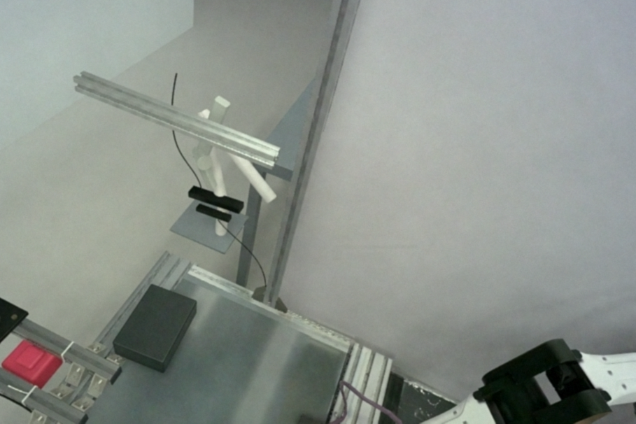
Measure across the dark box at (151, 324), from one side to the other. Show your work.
True span ≈ 11.6 cm
Edge pixels: (130, 313), (181, 340)
Span in pixels = √((181 - 130)² + (340 - 313)²) = 58 px
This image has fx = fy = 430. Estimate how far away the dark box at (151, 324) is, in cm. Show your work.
Depth = focal length × true span / span in pixels = 430 × 11.6 / 58 = 86.0 cm
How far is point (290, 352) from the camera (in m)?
0.931
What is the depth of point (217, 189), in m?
1.050
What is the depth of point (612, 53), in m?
0.496
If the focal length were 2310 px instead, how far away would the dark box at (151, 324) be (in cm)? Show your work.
Depth = focal length × true span / span in pixels = 2310 × 11.6 / 58 = 462.0 cm
